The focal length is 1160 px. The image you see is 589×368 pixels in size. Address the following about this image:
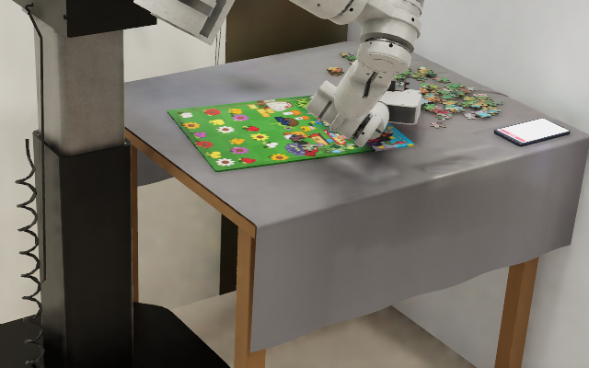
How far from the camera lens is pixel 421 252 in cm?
227.4

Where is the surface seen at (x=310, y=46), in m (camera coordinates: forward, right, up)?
(3.015, 0.042, 0.356)

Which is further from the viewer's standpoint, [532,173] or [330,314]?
[532,173]

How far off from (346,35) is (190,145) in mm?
917

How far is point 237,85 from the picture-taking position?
259.1 cm

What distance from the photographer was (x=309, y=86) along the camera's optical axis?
260.8 cm

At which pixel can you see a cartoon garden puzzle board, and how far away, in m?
[250,126], 2.375 m

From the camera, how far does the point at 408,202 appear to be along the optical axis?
7.192 feet

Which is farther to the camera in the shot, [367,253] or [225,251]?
[225,251]

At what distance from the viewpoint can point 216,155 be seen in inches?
88.19

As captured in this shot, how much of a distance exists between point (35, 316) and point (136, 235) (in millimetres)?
426

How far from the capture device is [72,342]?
2223 mm

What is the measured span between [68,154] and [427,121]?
0.787m

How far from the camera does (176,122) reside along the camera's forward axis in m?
2.374

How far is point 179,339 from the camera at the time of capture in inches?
98.05

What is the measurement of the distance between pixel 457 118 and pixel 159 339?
0.793 metres

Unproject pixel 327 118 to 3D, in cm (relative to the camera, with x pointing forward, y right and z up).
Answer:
(213.5, 6.0, 12.1)

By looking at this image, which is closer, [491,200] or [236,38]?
[491,200]
